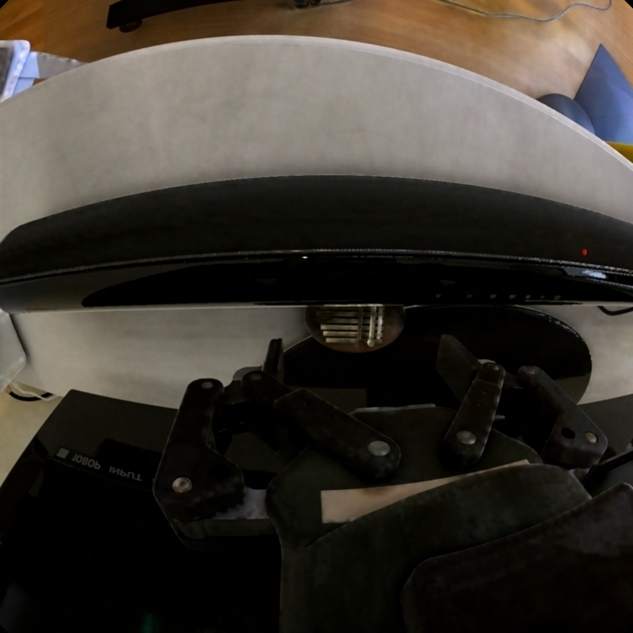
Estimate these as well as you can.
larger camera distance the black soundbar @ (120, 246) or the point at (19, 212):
point at (19, 212)
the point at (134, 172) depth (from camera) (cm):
17.6
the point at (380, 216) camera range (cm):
13.0
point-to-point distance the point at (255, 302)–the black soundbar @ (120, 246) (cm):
7.7
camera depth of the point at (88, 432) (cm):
18.9
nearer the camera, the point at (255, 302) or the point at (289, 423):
point at (289, 423)
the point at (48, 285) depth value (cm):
13.3
